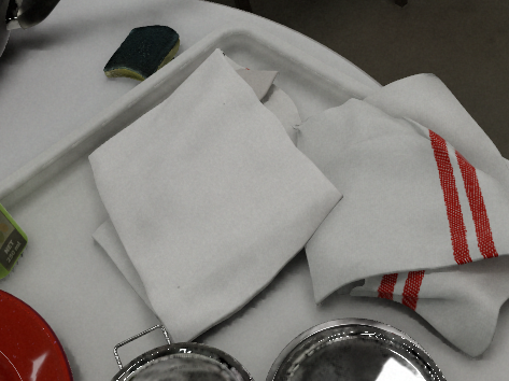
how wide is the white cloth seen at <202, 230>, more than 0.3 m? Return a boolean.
False

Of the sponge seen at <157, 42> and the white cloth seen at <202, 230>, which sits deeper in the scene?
The sponge

